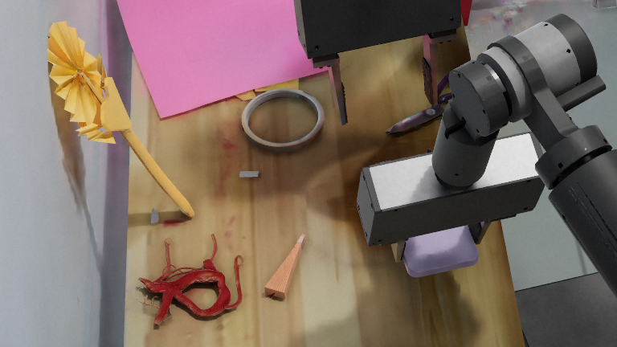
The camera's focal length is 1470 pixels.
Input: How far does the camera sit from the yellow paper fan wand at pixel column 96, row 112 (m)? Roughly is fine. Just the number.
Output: 1.4
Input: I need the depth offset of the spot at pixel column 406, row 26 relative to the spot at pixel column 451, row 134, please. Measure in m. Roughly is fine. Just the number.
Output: 0.3
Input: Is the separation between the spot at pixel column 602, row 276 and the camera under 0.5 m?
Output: no
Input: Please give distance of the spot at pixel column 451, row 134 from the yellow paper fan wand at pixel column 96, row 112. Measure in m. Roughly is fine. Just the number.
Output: 0.4
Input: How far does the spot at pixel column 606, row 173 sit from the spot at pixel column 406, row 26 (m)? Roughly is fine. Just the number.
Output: 0.4
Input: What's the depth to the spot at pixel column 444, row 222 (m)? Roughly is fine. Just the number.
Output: 1.3
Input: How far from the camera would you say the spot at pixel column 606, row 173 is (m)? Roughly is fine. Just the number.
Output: 1.1
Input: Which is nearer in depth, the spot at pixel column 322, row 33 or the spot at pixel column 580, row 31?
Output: spot at pixel column 580, row 31
